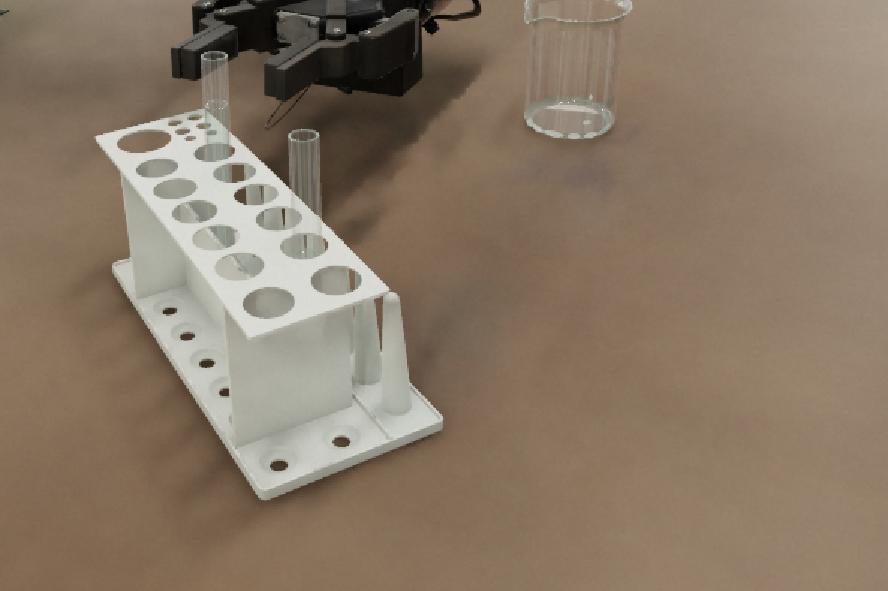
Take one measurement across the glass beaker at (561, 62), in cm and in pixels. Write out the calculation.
True size ≈ 6.6 cm
Edges: (527, 62), (619, 62)
Size in pixels = 619 - 527 = 92 px
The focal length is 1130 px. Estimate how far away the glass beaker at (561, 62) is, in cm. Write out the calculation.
Depth = focal length × true size / size in pixels = 1130 × 6.6 / 92 = 81.1 cm
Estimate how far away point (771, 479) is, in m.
0.528
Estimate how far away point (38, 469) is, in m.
0.553
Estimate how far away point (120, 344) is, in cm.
64.0
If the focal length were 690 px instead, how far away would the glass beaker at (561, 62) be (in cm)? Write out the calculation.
Depth = focal length × true size / size in pixels = 690 × 6.6 / 92 = 49.5 cm
